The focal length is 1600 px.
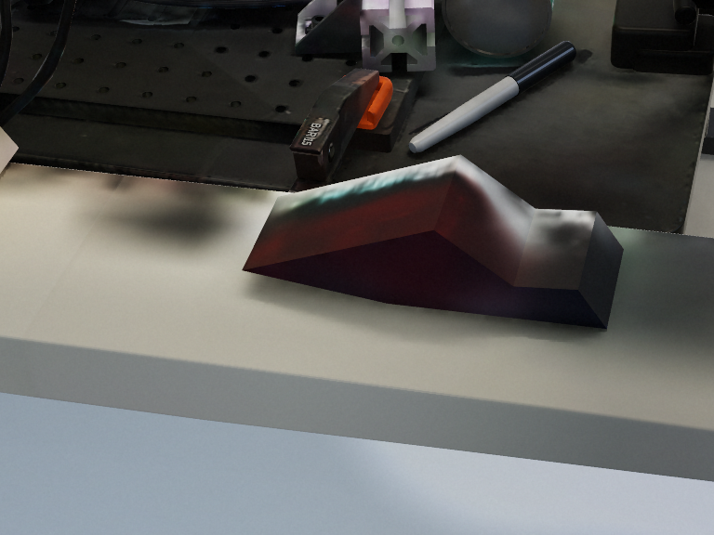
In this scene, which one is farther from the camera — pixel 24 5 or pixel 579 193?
pixel 24 5

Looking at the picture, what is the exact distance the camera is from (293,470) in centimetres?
26.8

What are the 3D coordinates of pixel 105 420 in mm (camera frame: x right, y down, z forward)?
(-42, 26, 272)

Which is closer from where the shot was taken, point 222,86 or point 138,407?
point 138,407

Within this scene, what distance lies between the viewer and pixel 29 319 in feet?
0.855

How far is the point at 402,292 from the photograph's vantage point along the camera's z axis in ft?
0.835

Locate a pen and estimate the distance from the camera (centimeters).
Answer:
(462, 116), 84.9 centimeters

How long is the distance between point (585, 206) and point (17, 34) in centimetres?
35.4

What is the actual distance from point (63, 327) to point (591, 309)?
8.4cm

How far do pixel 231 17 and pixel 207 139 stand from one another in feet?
0.352

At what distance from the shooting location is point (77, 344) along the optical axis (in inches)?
10.04

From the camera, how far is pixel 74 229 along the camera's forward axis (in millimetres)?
278

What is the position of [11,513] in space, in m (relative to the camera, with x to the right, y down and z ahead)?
(-0.063, 0.045, 0.297)

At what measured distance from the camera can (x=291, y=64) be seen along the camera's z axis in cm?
89.4

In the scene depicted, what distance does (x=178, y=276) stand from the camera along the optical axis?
0.874 feet

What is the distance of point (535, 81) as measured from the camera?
87.8 centimetres

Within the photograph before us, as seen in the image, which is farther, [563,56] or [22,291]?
[563,56]

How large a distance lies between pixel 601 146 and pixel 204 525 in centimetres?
58.6
